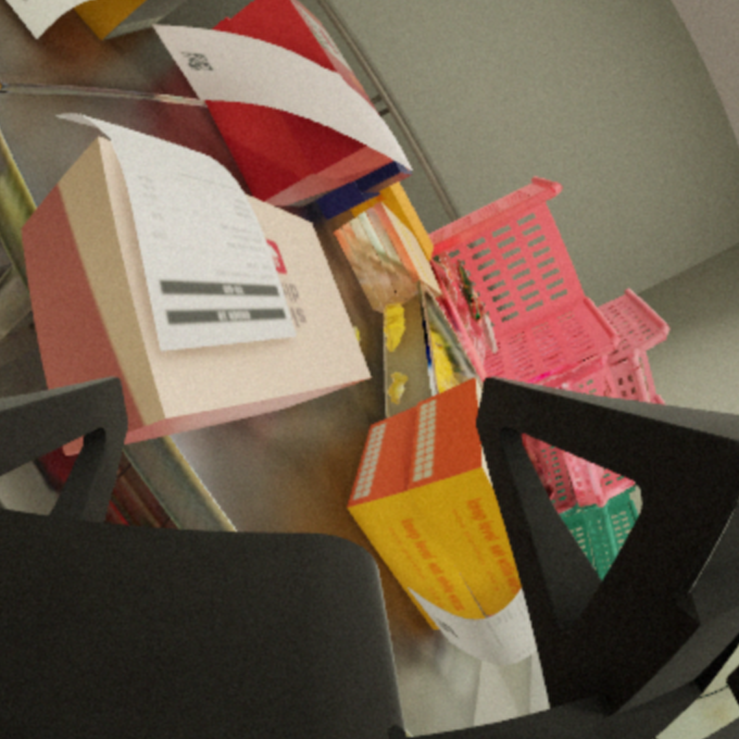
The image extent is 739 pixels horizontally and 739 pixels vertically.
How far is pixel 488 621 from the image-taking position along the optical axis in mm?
318

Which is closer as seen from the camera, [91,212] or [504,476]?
[504,476]

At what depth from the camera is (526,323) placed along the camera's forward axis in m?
1.07

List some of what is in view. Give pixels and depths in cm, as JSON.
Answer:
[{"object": "red meal box", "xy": [334, 137], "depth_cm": 35.3}, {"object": "pink storage container", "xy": [604, 339], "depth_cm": 82.2}]

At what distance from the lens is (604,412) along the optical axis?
0.07m

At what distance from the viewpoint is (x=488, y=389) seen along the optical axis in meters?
0.12

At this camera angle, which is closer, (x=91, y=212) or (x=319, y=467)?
(x=91, y=212)

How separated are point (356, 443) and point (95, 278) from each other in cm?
28.2

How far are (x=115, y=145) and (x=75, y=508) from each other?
0.13 meters

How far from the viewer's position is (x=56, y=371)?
15.5 centimetres

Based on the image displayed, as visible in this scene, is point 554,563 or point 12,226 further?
point 12,226

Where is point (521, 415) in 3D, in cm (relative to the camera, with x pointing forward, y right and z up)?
(9.9, 3.2, -1.0)

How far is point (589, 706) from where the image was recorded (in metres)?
0.06

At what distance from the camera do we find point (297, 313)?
0.23 m

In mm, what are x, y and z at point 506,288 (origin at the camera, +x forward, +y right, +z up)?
(1048, 313, 178)

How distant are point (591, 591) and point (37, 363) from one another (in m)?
0.90

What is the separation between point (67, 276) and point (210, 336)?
0.200 feet

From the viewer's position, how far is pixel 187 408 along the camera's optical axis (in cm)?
14.2
